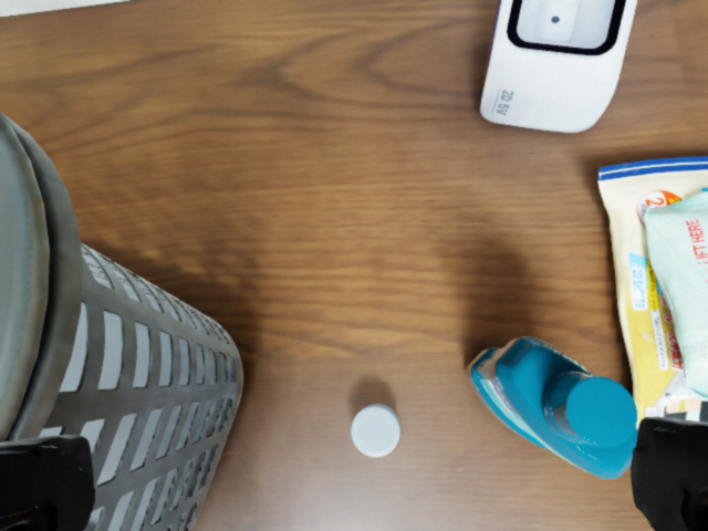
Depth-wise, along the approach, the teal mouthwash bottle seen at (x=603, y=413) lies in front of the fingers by 0.10 m.
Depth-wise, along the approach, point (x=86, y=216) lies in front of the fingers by 0.34 m.
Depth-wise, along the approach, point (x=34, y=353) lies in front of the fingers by 0.02 m.
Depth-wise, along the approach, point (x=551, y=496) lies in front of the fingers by 0.23 m.
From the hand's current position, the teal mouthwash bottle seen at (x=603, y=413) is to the right.
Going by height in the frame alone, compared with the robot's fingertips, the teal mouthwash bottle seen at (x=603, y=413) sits higher.
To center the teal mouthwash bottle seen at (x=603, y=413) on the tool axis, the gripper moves 0.09 m right and 0.03 m down.
